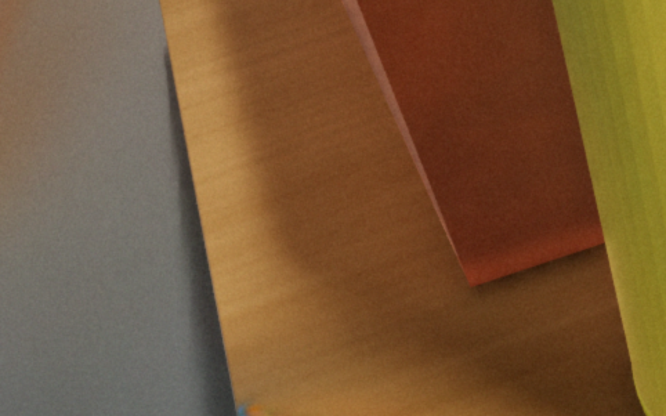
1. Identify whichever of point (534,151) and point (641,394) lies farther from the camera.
Point (534,151).
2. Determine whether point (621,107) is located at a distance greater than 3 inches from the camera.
Yes.
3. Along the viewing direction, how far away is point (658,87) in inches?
5.8 inches.
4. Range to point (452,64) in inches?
8.4 inches.
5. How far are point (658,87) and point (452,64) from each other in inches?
2.7 inches.
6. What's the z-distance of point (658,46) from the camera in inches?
5.6 inches.
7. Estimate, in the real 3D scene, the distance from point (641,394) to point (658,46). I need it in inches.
2.7 inches.
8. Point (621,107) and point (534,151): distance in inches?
2.8 inches.
